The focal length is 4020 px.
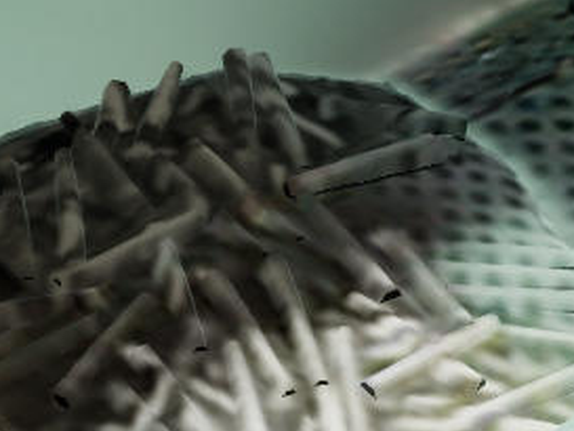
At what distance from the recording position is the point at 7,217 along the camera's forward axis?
541mm

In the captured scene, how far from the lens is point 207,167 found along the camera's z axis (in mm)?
552

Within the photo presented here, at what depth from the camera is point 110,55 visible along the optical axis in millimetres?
582

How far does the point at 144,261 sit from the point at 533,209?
57 mm

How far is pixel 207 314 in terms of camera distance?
53.2 centimetres

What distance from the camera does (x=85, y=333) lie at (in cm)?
52.8

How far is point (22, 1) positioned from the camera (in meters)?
0.589

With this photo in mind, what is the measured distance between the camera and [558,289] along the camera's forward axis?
545 mm

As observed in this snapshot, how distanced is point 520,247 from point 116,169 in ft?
0.184

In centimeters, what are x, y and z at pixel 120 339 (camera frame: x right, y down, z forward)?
(-2.2, 1.6, 52.7)

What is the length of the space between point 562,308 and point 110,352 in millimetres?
63

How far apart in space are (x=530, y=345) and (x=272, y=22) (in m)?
0.079

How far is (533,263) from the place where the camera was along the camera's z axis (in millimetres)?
547

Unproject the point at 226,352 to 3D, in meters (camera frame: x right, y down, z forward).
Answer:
(-0.008, 0.018, 0.527)

